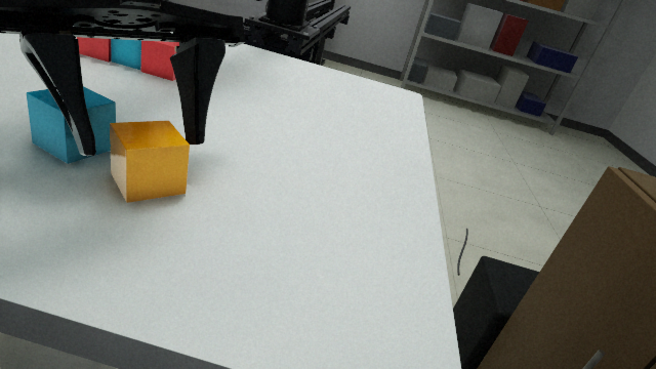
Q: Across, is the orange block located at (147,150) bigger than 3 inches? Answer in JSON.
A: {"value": false}
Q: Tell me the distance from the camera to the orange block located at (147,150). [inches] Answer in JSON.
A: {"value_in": 10.1}
